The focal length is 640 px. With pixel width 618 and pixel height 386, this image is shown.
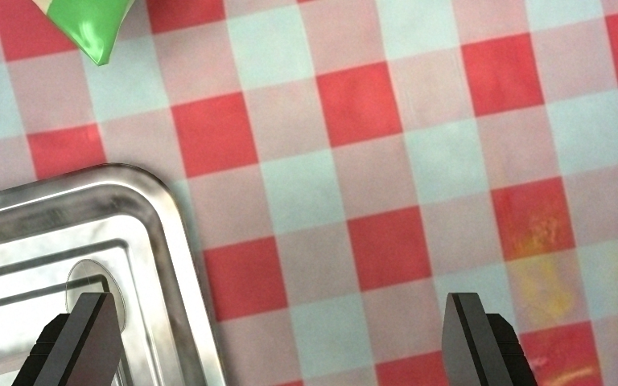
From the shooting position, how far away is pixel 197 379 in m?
0.34

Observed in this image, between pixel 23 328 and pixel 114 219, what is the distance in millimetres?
76

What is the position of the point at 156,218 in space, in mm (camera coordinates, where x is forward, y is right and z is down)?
(332, -79, 13)

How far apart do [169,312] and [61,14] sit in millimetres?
167

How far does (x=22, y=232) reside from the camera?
343 millimetres

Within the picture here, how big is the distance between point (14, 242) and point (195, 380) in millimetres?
122

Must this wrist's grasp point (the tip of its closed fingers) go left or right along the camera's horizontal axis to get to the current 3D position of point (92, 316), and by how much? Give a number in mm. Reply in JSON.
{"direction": "left", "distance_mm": 44}

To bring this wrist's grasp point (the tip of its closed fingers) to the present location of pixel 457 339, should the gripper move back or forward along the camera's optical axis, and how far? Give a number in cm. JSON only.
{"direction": "back", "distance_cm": 2.0}

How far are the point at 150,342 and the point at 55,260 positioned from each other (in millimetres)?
67

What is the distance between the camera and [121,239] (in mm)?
345

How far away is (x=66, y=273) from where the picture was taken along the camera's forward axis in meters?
0.34

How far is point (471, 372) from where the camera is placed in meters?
0.14

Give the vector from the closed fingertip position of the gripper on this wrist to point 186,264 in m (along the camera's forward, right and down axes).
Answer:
(0.159, -0.056, 0.007)

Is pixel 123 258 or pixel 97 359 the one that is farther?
pixel 123 258

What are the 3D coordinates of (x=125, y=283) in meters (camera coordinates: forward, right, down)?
(0.344, -0.099, 0.049)

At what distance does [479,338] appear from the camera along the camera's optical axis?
0.14 metres

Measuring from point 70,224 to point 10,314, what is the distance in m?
0.06

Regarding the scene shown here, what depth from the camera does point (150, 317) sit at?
34.6 cm

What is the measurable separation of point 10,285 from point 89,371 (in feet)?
0.74

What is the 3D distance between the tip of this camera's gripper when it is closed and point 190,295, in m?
0.17

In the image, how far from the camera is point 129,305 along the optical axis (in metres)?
0.34

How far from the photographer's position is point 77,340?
14.4 cm

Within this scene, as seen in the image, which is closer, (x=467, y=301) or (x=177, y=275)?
(x=467, y=301)

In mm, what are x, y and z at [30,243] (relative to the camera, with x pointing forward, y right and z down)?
(345, -150, 27)
